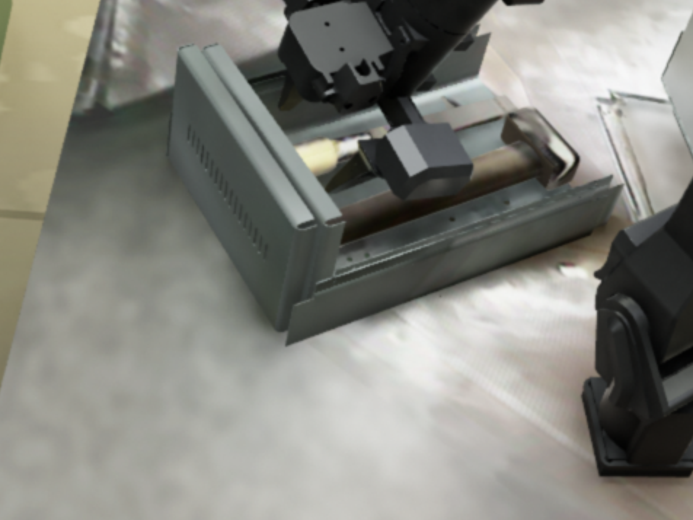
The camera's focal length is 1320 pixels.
Measure the straight-line distance from the point at (354, 107) to the point at (568, 174). [centimetres] Answer in a sentence.
I get 22.5 centimetres.
Measure the straight-line distance from the point at (638, 299) to the point at (329, 31). [centimetres] Answer in a sentence.
I get 24.8 centimetres.
Measure the straight-line distance from the point at (536, 213) to the point at (214, 226). [centimetres] Answer in a sentence.
I get 21.8 centimetres.
Which one is farther, camera-wise: the point at (568, 174) or the point at (443, 166)? Answer in a sentence.
My answer is the point at (568, 174).
Can you tell how far the point at (214, 226) is from the camera? [centimetres] Tell me briefly.
Roughly 89.7 centimetres.
i need the depth for the point at (354, 107)
[centimetres] Answer in a sentence.
The camera is 80.4 centimetres from the point at (354, 107).
